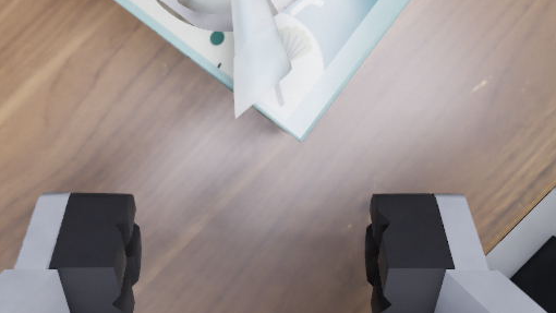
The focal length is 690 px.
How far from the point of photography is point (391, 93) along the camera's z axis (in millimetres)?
339

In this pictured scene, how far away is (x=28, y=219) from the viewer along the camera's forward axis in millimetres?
337

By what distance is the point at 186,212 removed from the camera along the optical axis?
339 millimetres

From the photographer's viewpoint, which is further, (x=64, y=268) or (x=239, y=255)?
(x=239, y=255)

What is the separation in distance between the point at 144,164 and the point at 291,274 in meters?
0.091

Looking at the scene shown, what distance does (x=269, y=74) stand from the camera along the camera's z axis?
19.1cm

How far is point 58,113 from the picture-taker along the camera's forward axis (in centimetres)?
33.4

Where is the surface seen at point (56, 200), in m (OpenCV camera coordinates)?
(-0.035, 0.007, 0.108)

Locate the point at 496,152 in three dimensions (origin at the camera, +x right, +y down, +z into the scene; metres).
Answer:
(0.108, -0.002, 0.342)

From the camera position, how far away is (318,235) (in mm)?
342

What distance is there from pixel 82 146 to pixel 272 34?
0.581ft

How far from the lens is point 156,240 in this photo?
34.0cm

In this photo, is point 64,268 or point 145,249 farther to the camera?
point 145,249

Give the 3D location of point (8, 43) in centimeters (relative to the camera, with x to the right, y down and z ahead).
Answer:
(-13.2, -5.5, 33.1)

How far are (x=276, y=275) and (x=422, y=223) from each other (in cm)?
24.3

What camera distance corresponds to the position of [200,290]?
0.342 meters

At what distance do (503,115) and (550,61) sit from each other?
3.5 centimetres

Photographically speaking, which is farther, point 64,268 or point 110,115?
point 110,115

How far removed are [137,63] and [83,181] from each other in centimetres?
6.4

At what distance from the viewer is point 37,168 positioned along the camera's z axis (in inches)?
13.21

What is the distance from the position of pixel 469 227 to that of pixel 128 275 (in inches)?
2.13
